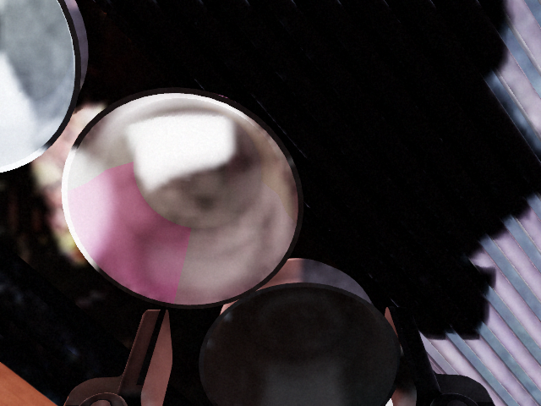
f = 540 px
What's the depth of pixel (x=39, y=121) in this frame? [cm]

13.8 centimetres.

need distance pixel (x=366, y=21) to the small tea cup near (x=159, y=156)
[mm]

69 millimetres.

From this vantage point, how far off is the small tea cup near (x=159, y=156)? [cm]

15.3 centimetres.

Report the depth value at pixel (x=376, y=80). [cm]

15.1 centimetres.

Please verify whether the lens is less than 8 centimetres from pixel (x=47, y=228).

No.

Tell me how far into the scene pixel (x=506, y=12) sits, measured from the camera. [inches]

5.7 inches.

